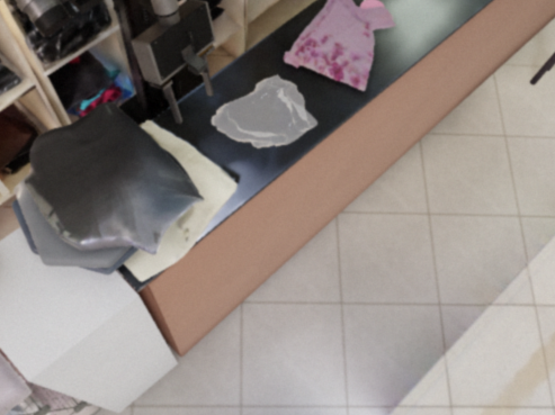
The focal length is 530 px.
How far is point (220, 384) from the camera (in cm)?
215.4
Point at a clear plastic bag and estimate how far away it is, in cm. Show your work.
Pixel: (236, 119)
Edges: (233, 139), (301, 95)
Size in the image = sqrt((301 - 233)^2 + (139 - 95)^2) = 81 px
Physical size: about 19.9 cm
Distance = focal length * physical size / size in the image = 530 * 19.9 / 81 = 130.2 cm
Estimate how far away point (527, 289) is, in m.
2.358
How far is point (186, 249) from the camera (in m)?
1.228
